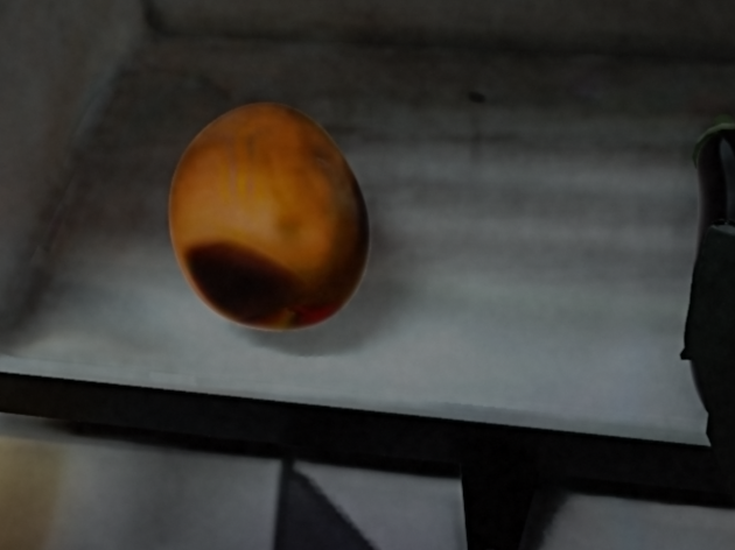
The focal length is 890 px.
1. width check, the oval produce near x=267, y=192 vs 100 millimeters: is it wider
no
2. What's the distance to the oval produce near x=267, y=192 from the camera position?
11.8 inches or so.
